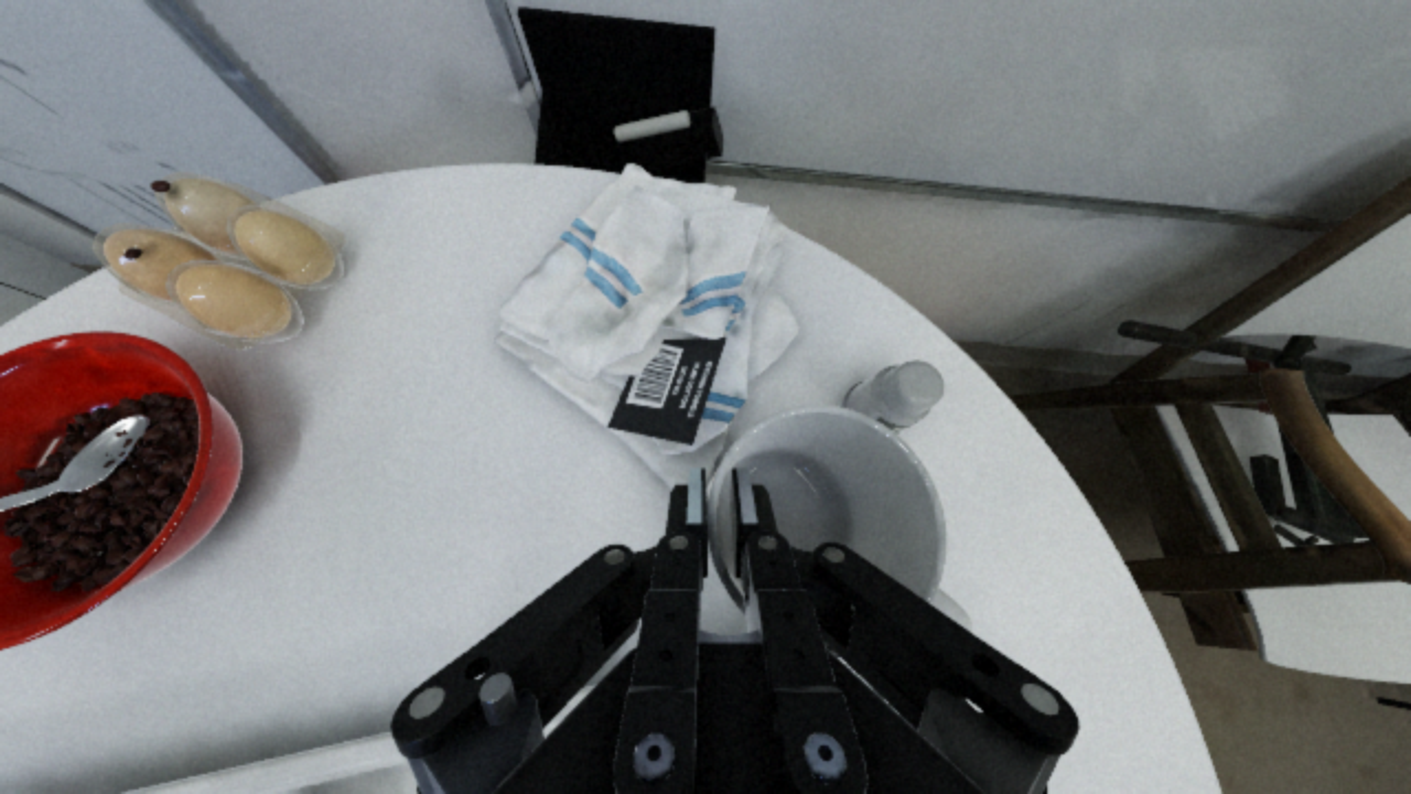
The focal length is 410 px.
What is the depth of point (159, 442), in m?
0.257
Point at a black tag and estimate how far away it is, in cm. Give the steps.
Location: (658, 387)
Edge pixels: (649, 436), (680, 339)
Apparent size = √((680 − 649)² + (436 − 339)²) = 102 px
Real size ≈ 6.6 cm
Distance = focal length × real size / apparent size = 410 × 6.6 / 102 = 26.5 cm
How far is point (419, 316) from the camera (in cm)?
30.7
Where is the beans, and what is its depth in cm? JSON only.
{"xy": [95, 563], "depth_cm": 23.1}
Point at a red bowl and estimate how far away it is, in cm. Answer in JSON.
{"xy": [93, 358], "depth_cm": 24.3}
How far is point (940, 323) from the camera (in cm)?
97.2
